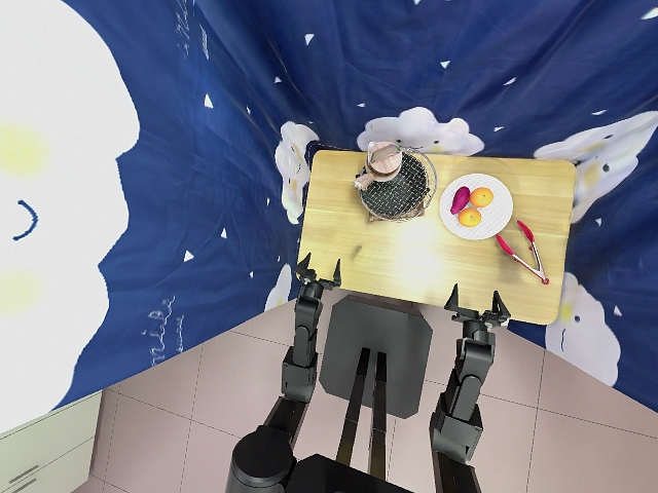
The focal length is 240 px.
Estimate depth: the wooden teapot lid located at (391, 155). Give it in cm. Measured from the camera, the wooden teapot lid located at (391, 155) is 72.2 cm away.
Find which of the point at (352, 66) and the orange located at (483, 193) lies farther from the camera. When the point at (352, 66) and the orange located at (483, 193) are compared by camera distance, the farther is the orange located at (483, 193).
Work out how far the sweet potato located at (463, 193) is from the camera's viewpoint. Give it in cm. Seen from the camera, the sweet potato located at (463, 193) lies at a depth of 88.9 cm.
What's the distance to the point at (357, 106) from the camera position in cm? The camera sees the point at (357, 106) at a depth of 78.3 cm.
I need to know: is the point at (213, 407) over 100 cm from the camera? yes
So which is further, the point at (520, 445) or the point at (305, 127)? Ranking the point at (520, 445) and the point at (305, 127) by depth, the farther comes out as the point at (520, 445).
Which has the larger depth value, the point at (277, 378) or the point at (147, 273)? Seen from the camera, of the point at (277, 378) and the point at (147, 273) the further one is the point at (277, 378).
